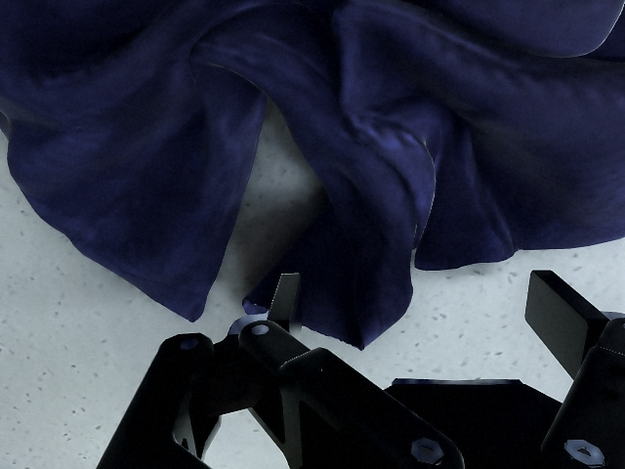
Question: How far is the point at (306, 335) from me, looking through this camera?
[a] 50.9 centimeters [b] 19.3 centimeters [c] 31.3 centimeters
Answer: b

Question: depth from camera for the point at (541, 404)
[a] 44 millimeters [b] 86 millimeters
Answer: b

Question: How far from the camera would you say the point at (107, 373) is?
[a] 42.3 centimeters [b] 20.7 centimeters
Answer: b

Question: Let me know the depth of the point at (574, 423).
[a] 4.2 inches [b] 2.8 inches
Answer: b

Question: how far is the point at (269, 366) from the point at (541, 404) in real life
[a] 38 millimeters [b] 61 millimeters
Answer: b

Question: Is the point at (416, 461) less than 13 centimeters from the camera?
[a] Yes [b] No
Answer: a

